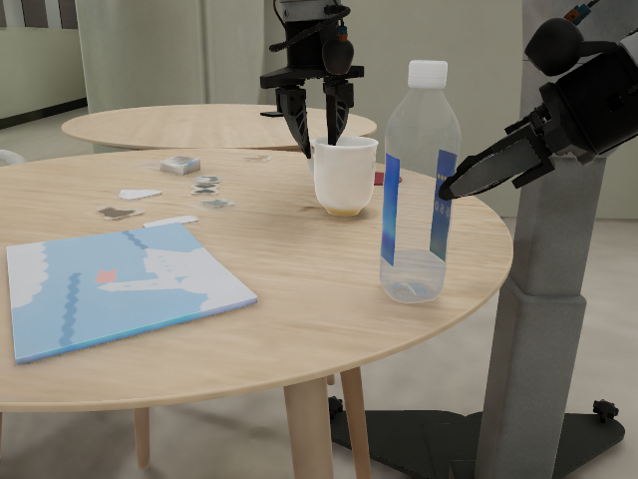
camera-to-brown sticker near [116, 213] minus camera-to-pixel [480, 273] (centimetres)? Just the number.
17.5
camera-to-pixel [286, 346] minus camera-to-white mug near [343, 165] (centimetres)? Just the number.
-29.1
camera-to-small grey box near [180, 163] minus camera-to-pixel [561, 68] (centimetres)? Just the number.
57.7
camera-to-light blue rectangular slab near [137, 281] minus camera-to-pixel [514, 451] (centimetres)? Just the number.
-49.4
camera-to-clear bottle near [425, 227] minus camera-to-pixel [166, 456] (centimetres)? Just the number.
-93.3
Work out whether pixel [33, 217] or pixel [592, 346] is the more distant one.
pixel [592, 346]
